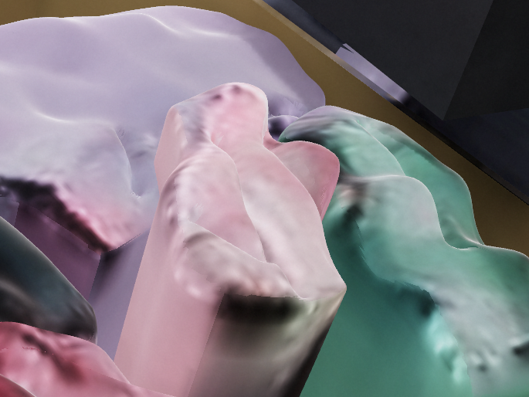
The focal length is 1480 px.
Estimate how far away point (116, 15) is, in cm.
61.4
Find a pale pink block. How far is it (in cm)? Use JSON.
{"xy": [250, 194], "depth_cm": 47.9}
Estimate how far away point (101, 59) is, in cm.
58.5
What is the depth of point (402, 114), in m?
0.589
